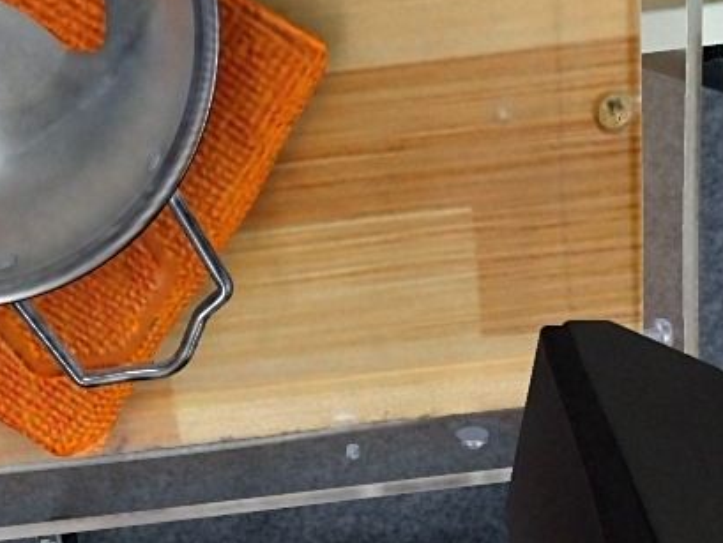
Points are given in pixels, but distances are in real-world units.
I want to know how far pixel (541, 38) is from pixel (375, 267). 5.7 cm
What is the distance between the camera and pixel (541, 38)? 21.3 cm
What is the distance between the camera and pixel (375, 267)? 22.4 cm
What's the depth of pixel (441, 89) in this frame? 21.5 cm
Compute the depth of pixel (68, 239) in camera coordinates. 18.9 cm
